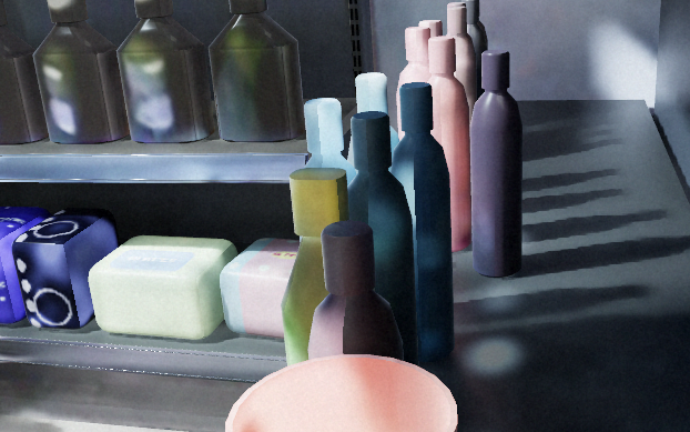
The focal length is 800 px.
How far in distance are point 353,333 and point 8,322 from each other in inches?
40.31

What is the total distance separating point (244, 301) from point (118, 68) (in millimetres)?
381

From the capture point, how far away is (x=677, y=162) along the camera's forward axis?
99.1 centimetres

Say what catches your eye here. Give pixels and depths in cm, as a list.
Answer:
- pale green pack [181, 285]: 110.2 cm
- dark purple bottle [495, 156]: 63.7 cm

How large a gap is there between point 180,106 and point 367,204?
2.375 ft

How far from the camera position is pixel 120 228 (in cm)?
153.8

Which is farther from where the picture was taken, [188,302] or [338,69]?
[338,69]

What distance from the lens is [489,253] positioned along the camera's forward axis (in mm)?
669

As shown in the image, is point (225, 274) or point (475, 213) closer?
point (475, 213)

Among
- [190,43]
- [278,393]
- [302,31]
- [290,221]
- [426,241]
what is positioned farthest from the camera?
[290,221]

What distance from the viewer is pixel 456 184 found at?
713 mm

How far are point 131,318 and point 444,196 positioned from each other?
29.17 inches

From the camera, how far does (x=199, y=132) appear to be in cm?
112.6

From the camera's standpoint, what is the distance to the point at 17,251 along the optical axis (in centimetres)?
115.6

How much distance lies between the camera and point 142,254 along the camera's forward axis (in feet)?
3.831

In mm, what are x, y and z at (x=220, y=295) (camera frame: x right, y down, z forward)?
(-178, 114, 1153)

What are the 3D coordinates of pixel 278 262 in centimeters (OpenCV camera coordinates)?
(-9.1, 6.5, 111.5)

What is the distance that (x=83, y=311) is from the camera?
118.3cm
